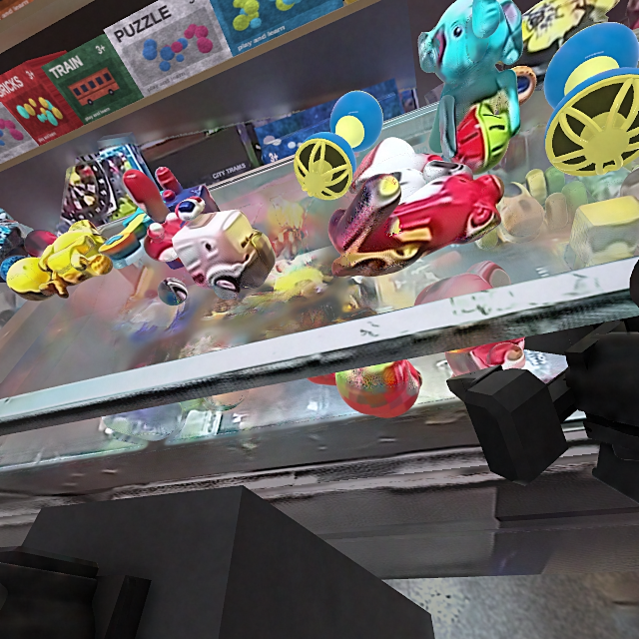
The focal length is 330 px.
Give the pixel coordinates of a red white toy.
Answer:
[395,212]

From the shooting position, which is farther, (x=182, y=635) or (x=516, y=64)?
(x=516, y=64)

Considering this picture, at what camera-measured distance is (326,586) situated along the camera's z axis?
25.0cm

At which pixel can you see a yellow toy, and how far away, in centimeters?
(66, 265), 37.9 centimeters

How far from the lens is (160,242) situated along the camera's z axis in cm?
27.7

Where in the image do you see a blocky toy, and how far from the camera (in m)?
(223, 265), 0.265 m

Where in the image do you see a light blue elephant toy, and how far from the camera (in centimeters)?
(470, 114), 26.7 centimeters

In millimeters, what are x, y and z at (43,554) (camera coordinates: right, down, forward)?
(-110, 93, 132)

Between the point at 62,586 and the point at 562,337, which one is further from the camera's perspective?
the point at 562,337

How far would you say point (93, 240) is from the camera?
0.412 meters

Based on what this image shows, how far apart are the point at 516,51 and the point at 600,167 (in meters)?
0.106

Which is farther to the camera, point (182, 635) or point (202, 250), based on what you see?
point (202, 250)

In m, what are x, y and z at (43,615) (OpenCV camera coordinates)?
(-0.100, 0.107, 0.120)

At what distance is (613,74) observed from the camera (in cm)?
20.0

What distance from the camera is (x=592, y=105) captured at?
0.216m

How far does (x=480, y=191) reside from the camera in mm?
213

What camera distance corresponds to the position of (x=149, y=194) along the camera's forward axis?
0.310 m

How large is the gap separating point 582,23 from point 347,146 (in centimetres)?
25.6

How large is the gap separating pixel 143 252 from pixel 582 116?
0.444m

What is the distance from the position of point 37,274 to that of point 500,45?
510mm

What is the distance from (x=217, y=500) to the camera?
17.2 cm
